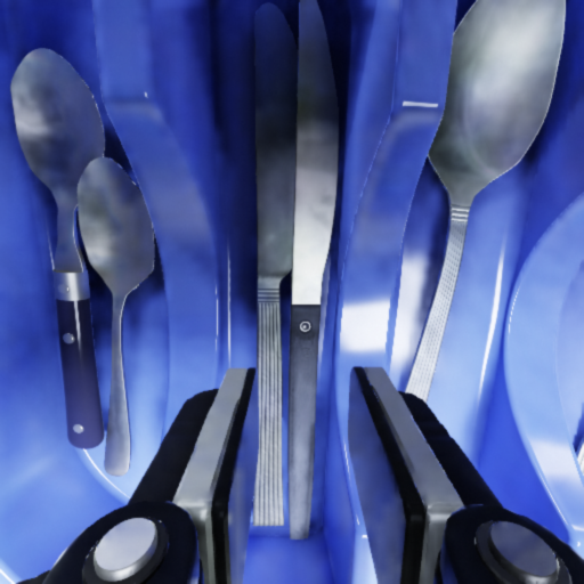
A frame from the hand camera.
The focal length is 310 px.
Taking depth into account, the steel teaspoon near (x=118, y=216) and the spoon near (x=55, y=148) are thirty-two millimetres apart.
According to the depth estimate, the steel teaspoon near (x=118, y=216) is one hundred fourteen millimetres from the camera.
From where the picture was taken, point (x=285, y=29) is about one hundred one millimetres away.
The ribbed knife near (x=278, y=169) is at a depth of one hundred ten millimetres.
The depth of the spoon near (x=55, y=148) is one hundred twelve millimetres.
